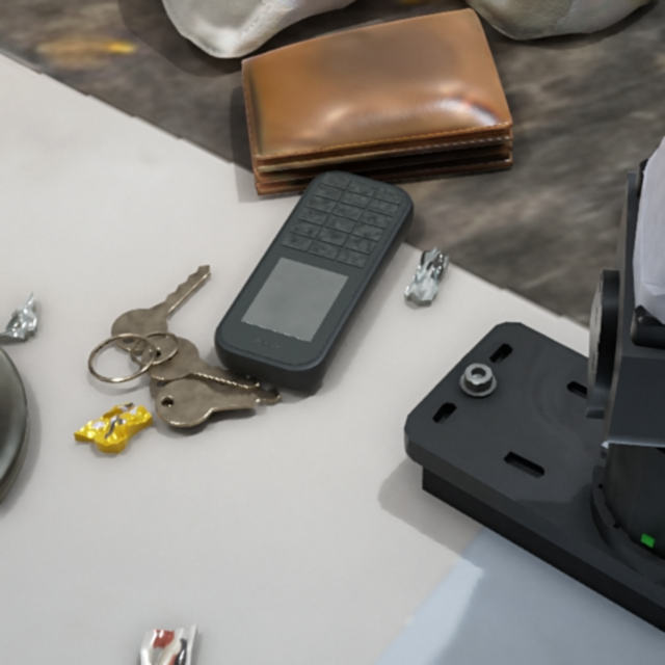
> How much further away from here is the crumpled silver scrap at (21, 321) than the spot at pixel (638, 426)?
203 millimeters, approximately.
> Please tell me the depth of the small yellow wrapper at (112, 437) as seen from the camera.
About 632 millimeters.
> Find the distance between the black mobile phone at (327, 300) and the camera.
The black mobile phone at (327, 300) sits about 661 millimeters away.
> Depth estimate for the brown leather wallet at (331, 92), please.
Roughly 723 millimeters.
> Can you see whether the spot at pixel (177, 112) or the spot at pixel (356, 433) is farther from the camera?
I think the spot at pixel (177, 112).
